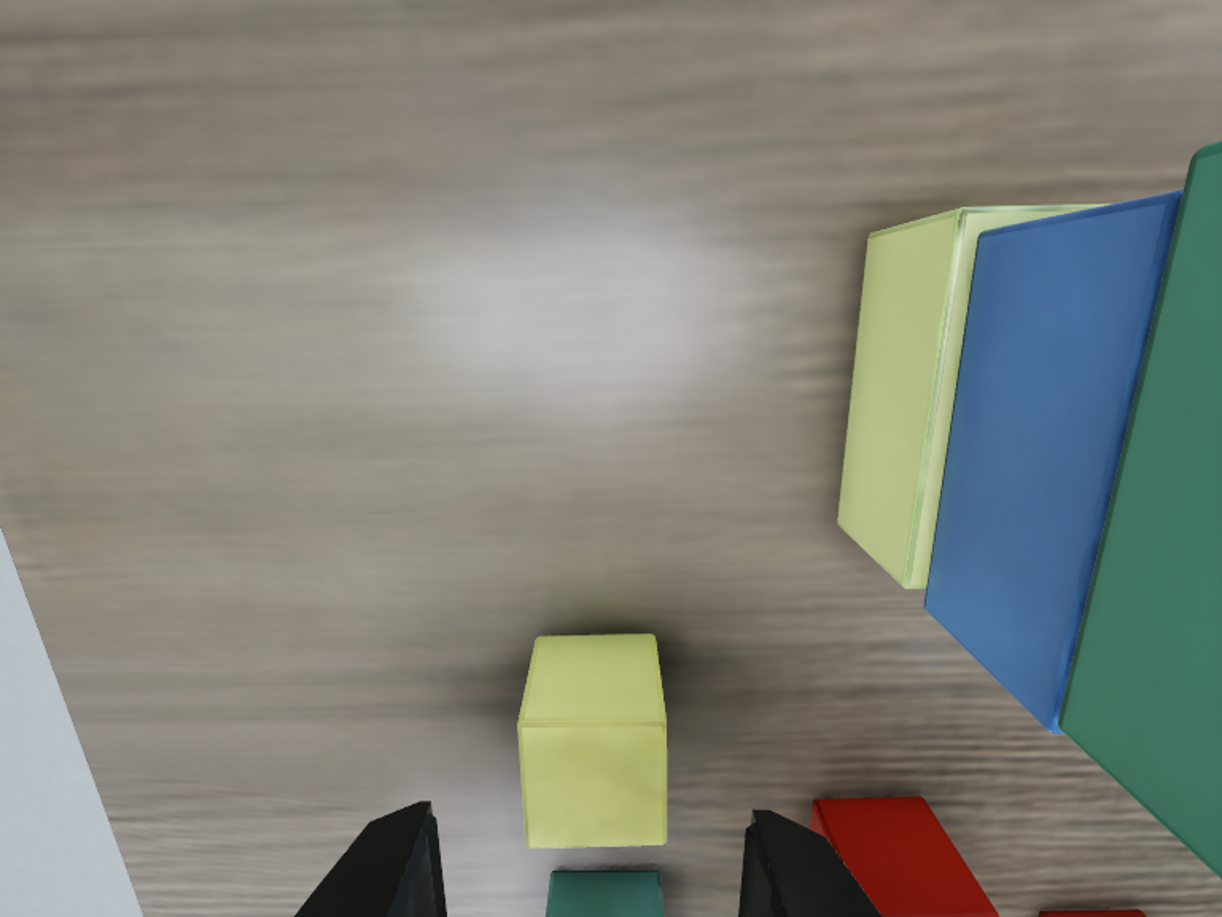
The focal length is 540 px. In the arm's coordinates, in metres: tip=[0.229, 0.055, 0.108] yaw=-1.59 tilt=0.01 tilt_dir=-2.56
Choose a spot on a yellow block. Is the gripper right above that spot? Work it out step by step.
Yellow block: at (589, 793)
Where the gripper would land: (596, 794)
Gap right in the picture: about -0.001 m
Gap up in the picture: about 0.000 m
Picture right, in the arm's axes = (cos(yaw), sin(yaw)) = (cos(-1.59), sin(-1.59)) = (-0.019, -1.000)
Picture up, in the arm's axes = (-sin(yaw), cos(yaw)) = (1.000, -0.019)
Move = gap right * picture right + gap up * picture up = -0.001 * (-0.019, -1.000) + 0.000 * (1.000, -0.019) = (0.000, 0.001) m
Target = tip + move = (0.229, 0.055) + (0.000, 0.001) = (0.229, 0.056) m
Length of the move = sqrt(0.000^2 + 0.001^2) = 0.001 m
Lined up (within 0.02 m)? 0.001 < 0.02, so yes
